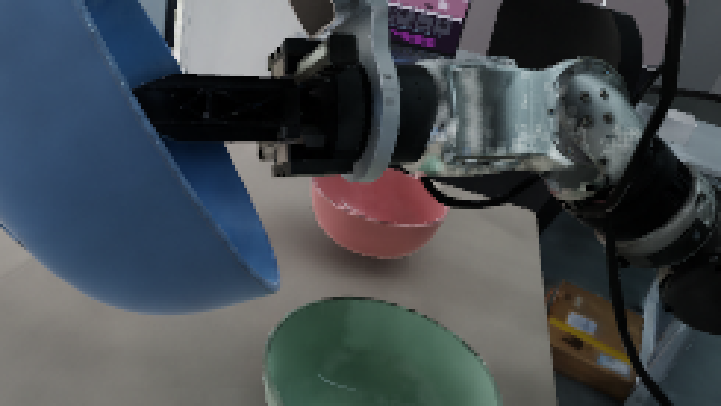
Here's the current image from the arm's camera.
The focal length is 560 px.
Looking through the camera, the blue bowl @ <42, 104> is about 4.4 in away.
The distance from the camera to point <113, 219> comes out to 4.8 in.
Looking through the camera, point <513, 7> is about 48.0 in away.
In this image, the depth of point <272, 198> is roughly 23.3 in.
